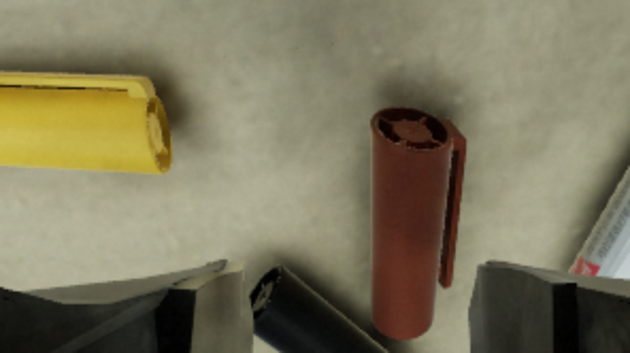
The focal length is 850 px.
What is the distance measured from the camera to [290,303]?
5.55 inches

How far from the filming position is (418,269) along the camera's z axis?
0.13 m

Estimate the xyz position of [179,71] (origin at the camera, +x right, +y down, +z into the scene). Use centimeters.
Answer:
(-2.0, -1.6, 12.6)

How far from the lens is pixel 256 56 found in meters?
0.12

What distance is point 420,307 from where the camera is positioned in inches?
5.44

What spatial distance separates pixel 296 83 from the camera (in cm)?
12.6

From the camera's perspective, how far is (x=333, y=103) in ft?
0.42

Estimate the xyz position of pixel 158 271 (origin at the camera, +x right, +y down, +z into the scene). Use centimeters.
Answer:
(-2.7, 1.7, 15.2)

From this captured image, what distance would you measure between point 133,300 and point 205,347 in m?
0.02

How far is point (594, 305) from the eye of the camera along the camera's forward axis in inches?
2.62

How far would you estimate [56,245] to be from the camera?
0.491 ft

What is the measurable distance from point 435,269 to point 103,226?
2.22 inches

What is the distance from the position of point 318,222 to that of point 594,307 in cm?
7.9
